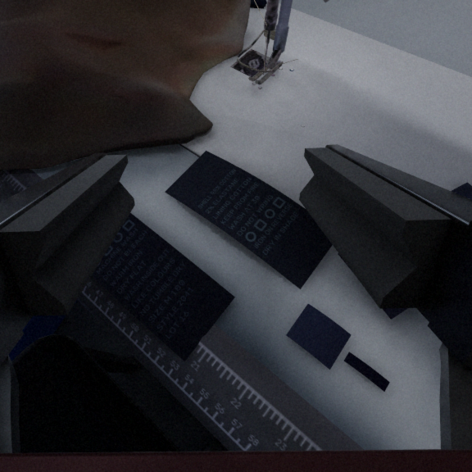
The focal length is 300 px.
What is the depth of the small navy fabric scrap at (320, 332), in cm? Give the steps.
Physical size ≈ 2.0 cm
Edges: (307, 351), (331, 319)
Size in the image = √((331 − 307)² + (351 − 319)²) = 40 px
Depth = focal length × physical size ÷ size in the image = 300 × 2.0 ÷ 40 = 15.0 cm
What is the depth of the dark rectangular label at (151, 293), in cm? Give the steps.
Physical size ≈ 4.0 cm
Edges: (134, 315), (183, 255)
Size in the image = √((183 − 134)² + (315 − 255)²) = 77 px
Depth = focal length × physical size ÷ size in the image = 300 × 4.0 ÷ 77 = 15.6 cm
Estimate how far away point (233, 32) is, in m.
0.234
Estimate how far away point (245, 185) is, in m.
0.178
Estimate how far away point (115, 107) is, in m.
0.200
